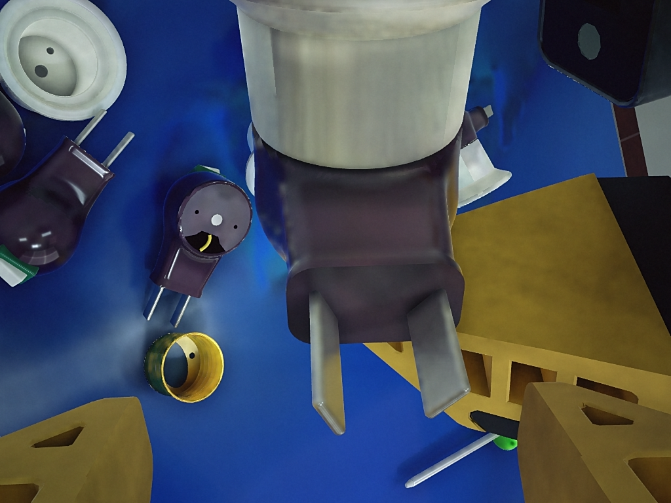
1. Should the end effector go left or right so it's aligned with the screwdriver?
right
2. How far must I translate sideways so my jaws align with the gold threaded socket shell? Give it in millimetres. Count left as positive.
55
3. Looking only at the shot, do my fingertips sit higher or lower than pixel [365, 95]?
lower
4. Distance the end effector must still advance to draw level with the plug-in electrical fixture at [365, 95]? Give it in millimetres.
21
